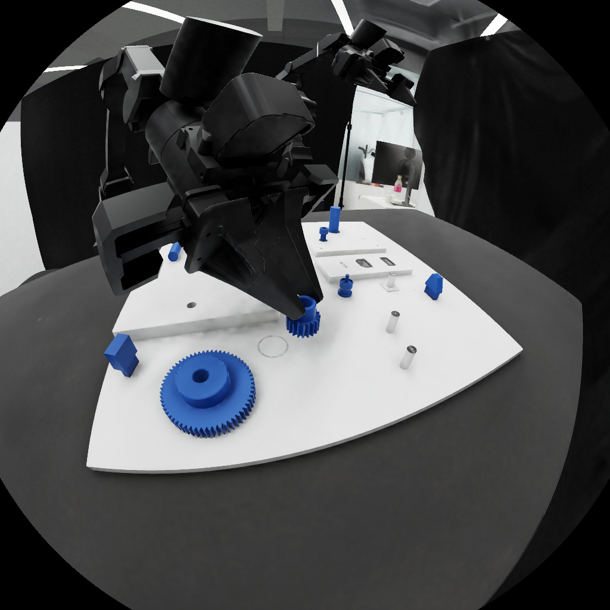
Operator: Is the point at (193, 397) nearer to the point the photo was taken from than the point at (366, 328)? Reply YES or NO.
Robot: YES
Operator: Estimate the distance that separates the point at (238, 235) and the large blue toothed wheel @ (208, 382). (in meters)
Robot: approximately 0.083 m
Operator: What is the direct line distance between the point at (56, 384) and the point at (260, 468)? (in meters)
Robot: approximately 0.198 m
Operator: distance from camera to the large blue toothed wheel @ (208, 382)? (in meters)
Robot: approximately 0.126 m
